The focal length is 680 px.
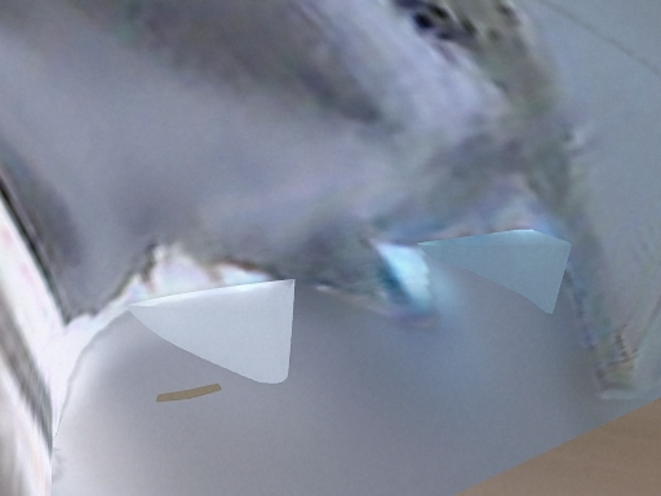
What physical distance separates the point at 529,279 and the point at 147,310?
0.119m

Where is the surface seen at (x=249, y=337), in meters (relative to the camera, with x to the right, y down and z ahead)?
(-0.023, 0.026, 0.197)

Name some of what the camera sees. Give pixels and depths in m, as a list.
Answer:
- curved tan strip (169, 397): 0.201 m

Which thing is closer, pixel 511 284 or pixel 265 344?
pixel 265 344

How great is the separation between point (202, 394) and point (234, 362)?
14 mm

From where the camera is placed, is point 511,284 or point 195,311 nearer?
point 195,311

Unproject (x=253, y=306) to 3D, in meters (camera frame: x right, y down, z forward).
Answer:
(-0.022, 0.017, 0.194)

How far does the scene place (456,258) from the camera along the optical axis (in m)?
0.213

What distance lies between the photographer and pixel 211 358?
204mm

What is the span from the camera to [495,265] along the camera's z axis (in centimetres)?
21.3

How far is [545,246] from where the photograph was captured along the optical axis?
0.209m

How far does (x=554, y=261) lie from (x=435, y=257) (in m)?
0.037

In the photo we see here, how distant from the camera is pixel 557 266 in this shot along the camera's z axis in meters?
0.213

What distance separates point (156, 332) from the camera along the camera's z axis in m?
0.203

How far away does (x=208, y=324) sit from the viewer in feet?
0.647

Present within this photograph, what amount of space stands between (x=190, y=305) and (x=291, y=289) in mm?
30

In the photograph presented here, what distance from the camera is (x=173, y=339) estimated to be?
203 mm
